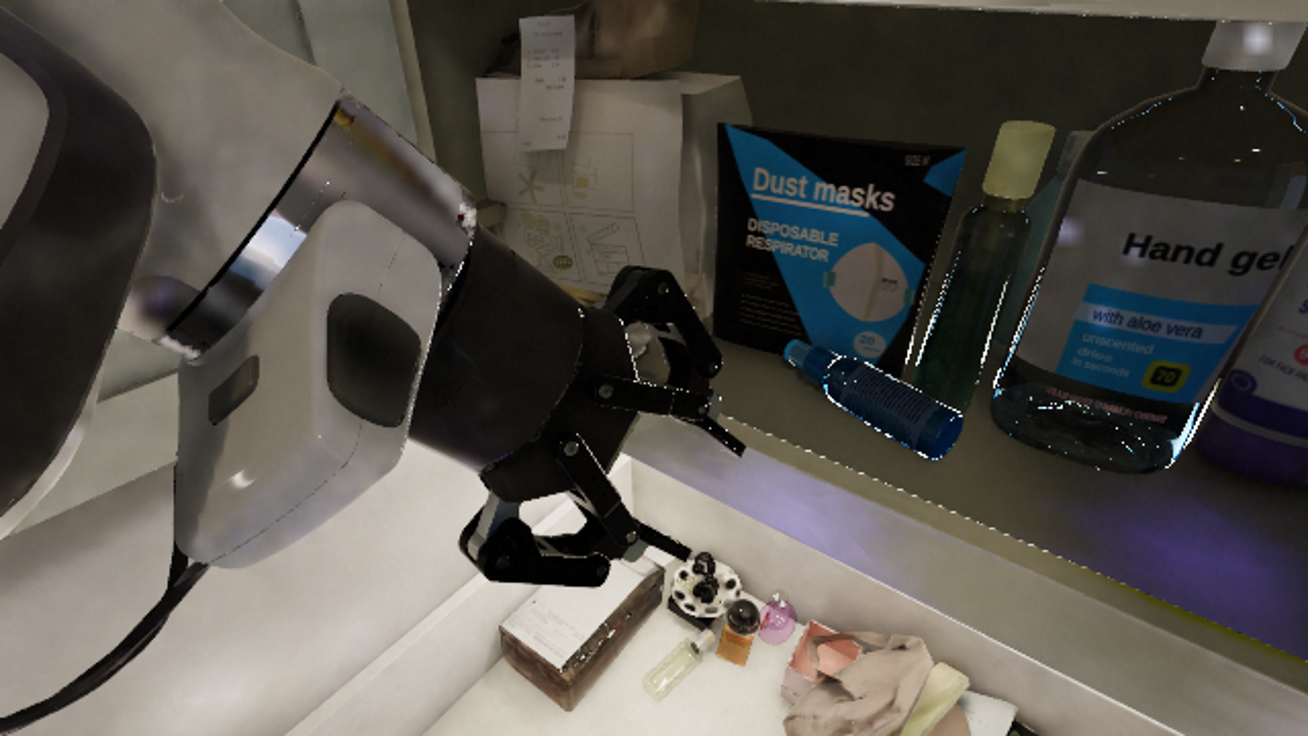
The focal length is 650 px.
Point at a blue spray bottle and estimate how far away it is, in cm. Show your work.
Pixel: (896, 403)
Opposite edges: (824, 372), (955, 441)
Apparent size = sqrt((955 - 824)^2 + (441 - 372)^2) = 148 px
Real size ≈ 8.7 cm
Distance = focal length * real size / apparent size = 650 * 8.7 / 148 = 38.2 cm
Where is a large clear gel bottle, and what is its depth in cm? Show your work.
Pixel: (1161, 240)
Opposite edges: (1097, 467), (1234, 69)
Apparent size = sqrt((1234 - 1097)^2 + (467 - 69)^2) = 421 px
Real size ≈ 20.5 cm
Distance = focal length * real size / apparent size = 650 * 20.5 / 421 = 31.7 cm
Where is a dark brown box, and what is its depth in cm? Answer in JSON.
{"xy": [614, 645], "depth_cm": 83.2}
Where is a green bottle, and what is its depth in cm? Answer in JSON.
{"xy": [967, 311], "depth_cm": 37.5}
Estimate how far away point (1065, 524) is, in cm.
34.2
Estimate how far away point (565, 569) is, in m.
0.260
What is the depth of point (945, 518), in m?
0.346
